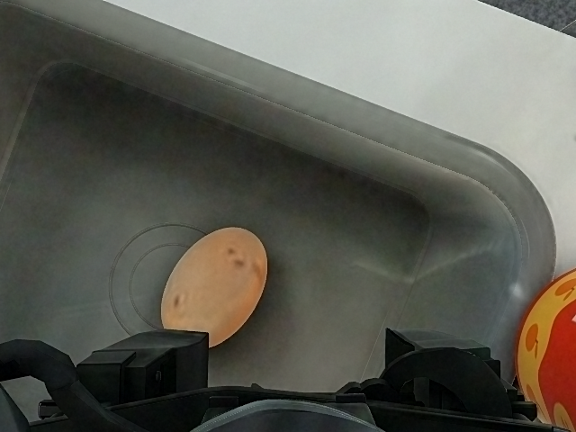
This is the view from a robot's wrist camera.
Query: How far away does the point at (499, 179) sit from the point where this was shot? Reply in plain English.
Result: The estimated depth of the point at (499, 179) from the camera is 22.9 centimeters.
Query: I'd like the distance from the camera to the point at (37, 93). Reply in plain English.
Result: As far as I can tell, the point at (37, 93) is 30.1 centimeters from the camera.
Query: Can you tell me which is farther away, the point at (7, 260) or the point at (445, 184)? Reply in plain English.
Result: Given the point at (7, 260) and the point at (445, 184), the farther one from the lens is the point at (7, 260).
